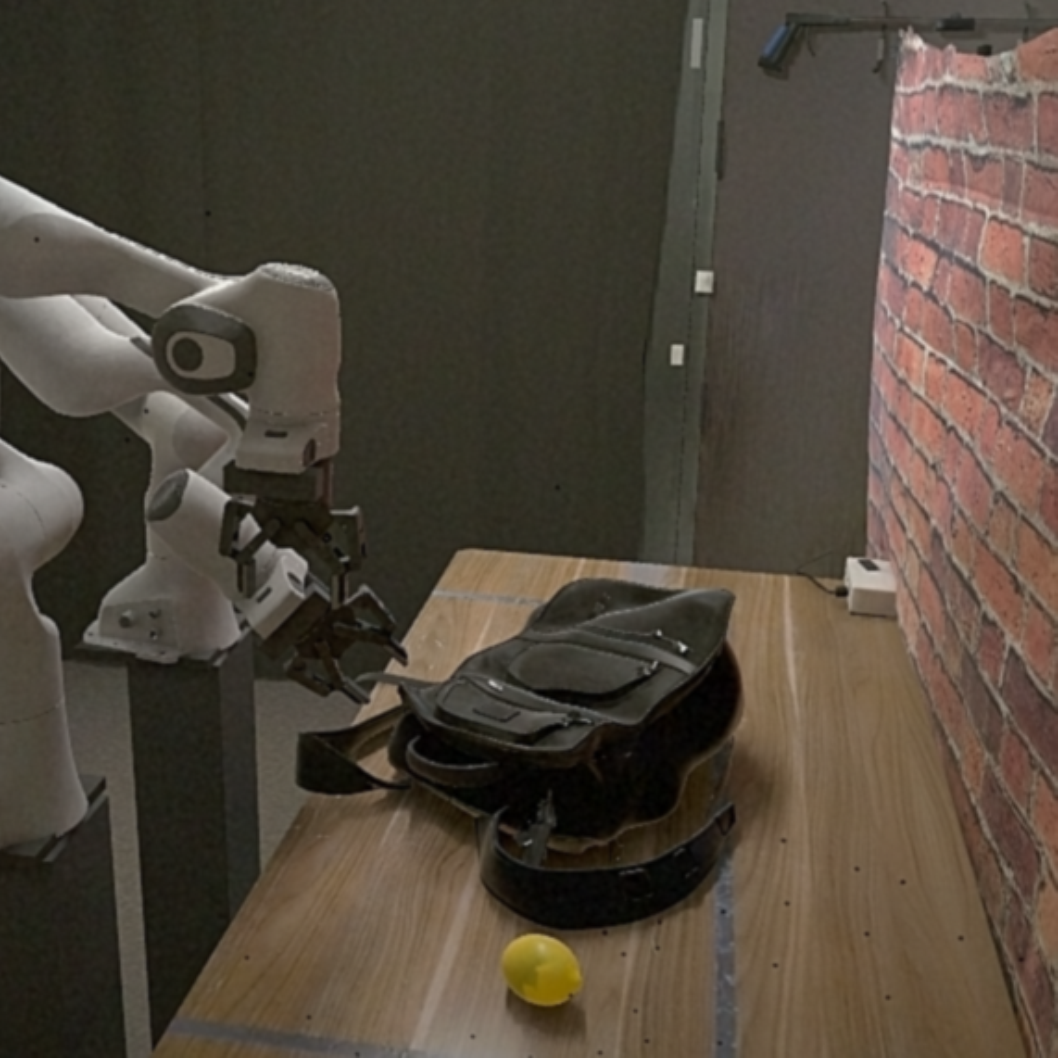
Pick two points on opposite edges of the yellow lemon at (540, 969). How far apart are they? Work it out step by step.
Physical size ≈ 6.0 cm
Endpoints: (517, 993), (564, 946)
Apparent size = √((564 - 517)² + (993 - 946)²) = 66 px
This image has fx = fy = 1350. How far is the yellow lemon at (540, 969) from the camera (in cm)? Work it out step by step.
Depth = focal length · physical size / apparent size = 1350 · 6.0 / 66 = 122.7 cm
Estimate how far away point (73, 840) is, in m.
1.483
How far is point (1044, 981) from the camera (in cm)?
121.8
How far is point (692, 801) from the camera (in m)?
1.565
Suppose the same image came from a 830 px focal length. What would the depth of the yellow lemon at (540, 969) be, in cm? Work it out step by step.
Depth = focal length · physical size / apparent size = 830 · 6.0 / 66 = 75.5 cm
